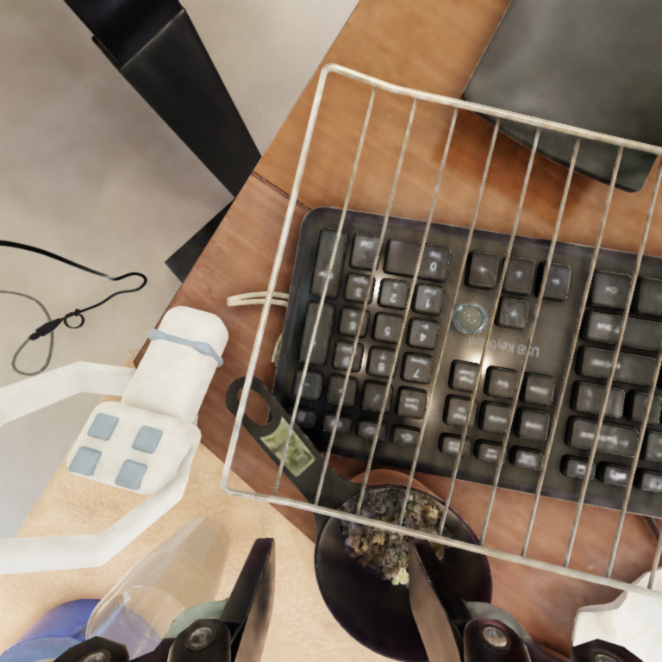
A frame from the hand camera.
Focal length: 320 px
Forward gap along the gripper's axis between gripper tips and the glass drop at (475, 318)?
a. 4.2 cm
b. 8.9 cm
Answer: a.
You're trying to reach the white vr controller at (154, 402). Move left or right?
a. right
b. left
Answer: b.
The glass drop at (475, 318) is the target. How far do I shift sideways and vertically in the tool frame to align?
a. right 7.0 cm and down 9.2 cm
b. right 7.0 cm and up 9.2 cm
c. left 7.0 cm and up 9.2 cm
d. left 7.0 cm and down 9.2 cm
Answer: b.
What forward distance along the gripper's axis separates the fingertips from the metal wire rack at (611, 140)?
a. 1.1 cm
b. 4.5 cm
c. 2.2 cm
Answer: c.
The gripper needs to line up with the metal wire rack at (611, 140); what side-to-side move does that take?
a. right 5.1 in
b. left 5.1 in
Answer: a.
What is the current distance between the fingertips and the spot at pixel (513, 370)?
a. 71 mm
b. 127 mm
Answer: b.
